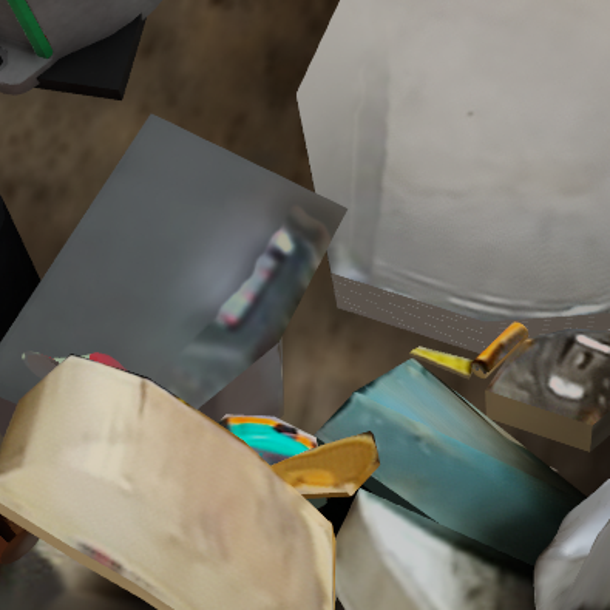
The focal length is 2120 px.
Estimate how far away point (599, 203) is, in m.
1.009
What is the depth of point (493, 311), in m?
0.996
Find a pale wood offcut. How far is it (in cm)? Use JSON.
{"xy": [192, 521], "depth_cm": 82.0}
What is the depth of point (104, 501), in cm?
82.4
